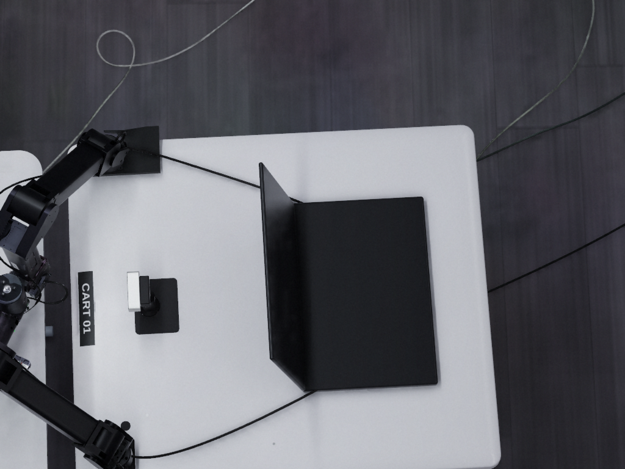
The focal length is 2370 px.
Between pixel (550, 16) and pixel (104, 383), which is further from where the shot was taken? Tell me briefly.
Looking at pixel (104, 383) and pixel (550, 16), the one further back is pixel (550, 16).
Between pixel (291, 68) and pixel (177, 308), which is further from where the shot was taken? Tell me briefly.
Looking at pixel (177, 308) and pixel (291, 68), the one further back is pixel (291, 68).
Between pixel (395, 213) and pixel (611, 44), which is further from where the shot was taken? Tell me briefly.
Looking at pixel (611, 44) and pixel (395, 213), the one further back is pixel (611, 44).
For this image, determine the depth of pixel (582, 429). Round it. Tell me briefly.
The distance from the camera to pixel (582, 429) is 530 cm.
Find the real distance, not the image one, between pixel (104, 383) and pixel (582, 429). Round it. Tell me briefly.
The distance from pixel (104, 383) to pixel (582, 429) is 126 cm.
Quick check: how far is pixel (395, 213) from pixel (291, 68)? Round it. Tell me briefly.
Measured in 3D, the distance from pixel (395, 213) to pixel (291, 68) is 101 cm.
